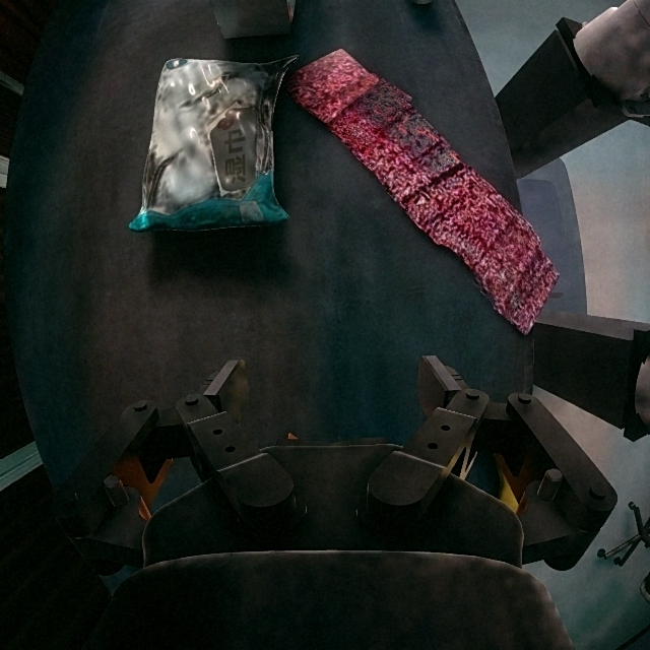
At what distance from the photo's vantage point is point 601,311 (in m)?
1.03

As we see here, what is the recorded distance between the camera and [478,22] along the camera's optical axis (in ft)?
2.96

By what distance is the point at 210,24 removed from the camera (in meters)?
0.29

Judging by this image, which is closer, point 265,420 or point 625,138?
point 265,420

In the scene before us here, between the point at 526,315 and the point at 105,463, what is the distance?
0.38 m

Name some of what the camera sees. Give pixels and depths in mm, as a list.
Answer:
- pink mottled strip (526, 301): 315 mm

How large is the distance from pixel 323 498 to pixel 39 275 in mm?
485

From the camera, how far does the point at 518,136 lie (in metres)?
0.50

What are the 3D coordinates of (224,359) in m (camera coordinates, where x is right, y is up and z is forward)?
(-0.105, -0.036, 0.331)

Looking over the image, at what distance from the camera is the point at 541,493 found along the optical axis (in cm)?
6.1

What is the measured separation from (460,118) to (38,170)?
576 mm

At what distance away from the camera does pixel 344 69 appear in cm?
28.9

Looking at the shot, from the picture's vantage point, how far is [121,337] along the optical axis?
33.2cm

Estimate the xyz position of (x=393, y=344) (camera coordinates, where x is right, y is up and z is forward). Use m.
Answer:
(0.070, -0.020, 0.326)

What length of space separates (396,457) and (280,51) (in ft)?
1.40

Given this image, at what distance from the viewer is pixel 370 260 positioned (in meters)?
0.32

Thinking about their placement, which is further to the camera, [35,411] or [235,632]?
[35,411]

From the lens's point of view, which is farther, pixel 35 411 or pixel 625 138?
pixel 625 138
